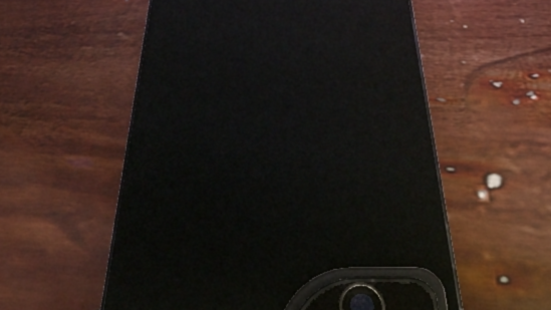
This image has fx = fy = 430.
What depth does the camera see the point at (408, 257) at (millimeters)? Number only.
88

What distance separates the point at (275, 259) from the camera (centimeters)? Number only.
9

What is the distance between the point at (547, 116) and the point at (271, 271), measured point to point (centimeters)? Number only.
13

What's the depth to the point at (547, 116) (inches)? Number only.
6

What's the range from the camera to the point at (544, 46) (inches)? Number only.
7

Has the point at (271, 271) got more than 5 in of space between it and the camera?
No

